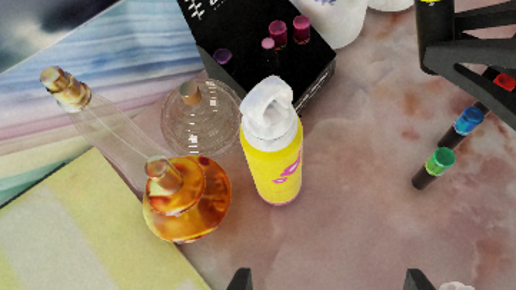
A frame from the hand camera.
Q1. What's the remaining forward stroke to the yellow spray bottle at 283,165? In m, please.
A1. 0.156 m

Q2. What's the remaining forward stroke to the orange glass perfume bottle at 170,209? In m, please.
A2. 0.153 m

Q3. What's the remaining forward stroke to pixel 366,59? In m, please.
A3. 0.376 m

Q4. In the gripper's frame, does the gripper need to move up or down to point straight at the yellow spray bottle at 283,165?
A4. down

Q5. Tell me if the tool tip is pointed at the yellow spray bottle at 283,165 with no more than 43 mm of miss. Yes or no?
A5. no

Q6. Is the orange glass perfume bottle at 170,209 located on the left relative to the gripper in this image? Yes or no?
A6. yes

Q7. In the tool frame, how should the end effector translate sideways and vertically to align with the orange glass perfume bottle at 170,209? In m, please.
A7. left by 0.112 m, down by 0.137 m

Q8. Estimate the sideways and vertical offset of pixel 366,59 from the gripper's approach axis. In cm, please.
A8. right by 7.5 cm, down by 10.9 cm

